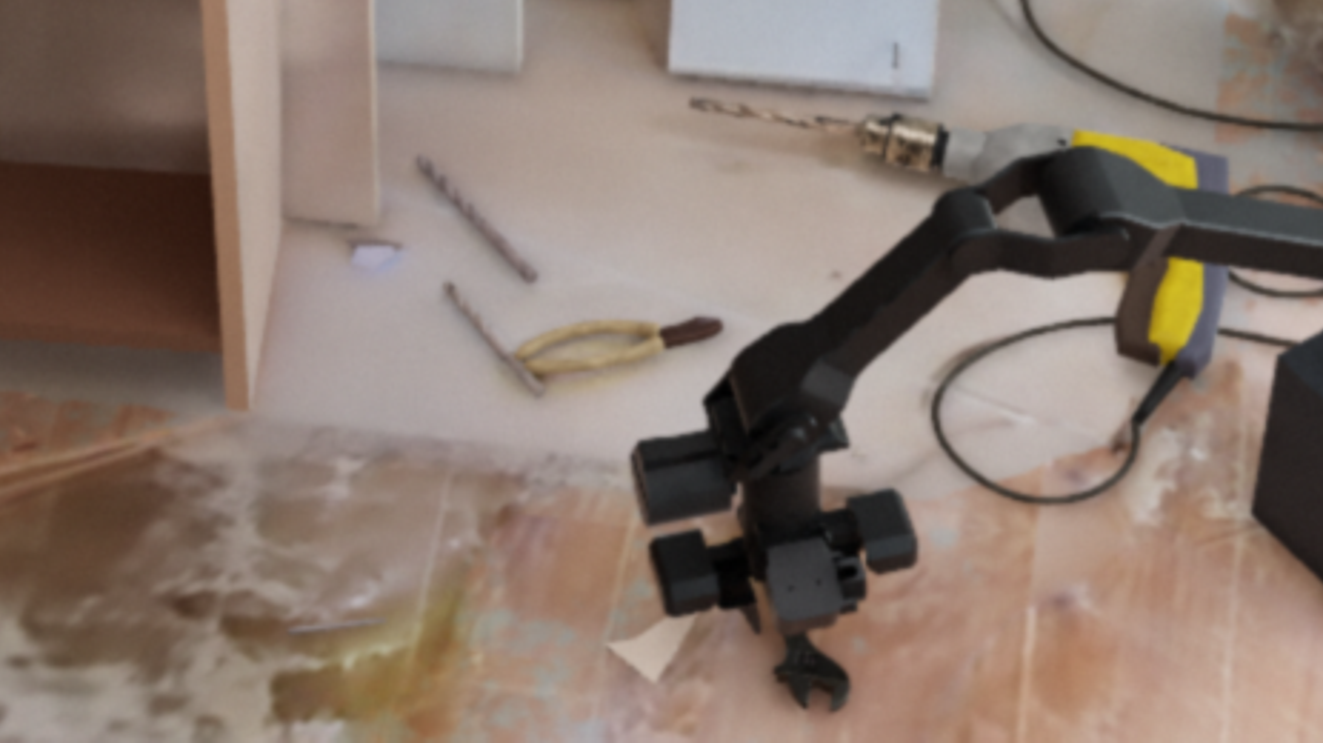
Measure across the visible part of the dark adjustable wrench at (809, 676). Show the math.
Real size ≈ 5.9 cm
Edge pixels: (785, 654), (842, 706)
Size in the image = sqrt((842 - 785)^2 + (706 - 654)^2) = 77 px
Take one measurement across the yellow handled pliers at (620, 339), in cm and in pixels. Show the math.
Real size ≈ 16.0 cm
Edge pixels: (518, 360), (719, 319)
Size in the image = sqrt((719 - 518)^2 + (360 - 319)^2) = 205 px
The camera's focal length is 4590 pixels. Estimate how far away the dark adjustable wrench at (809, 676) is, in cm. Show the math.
Distance from the camera = focal length * real size / size in the image = 4590 * 5.9 / 77 = 351.7 cm
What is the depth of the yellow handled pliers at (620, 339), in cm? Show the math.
Distance from the camera = focal length * real size / size in the image = 4590 * 16.0 / 205 = 358.2 cm
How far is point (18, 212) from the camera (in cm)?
353.2
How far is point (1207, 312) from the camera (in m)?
3.52
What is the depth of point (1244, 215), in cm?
312.8
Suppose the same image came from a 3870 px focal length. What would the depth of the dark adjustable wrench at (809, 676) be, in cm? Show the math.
Distance from the camera = focal length * real size / size in the image = 3870 * 5.9 / 77 = 296.5 cm
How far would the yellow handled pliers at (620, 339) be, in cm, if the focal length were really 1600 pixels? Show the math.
Distance from the camera = focal length * real size / size in the image = 1600 * 16.0 / 205 = 124.9 cm
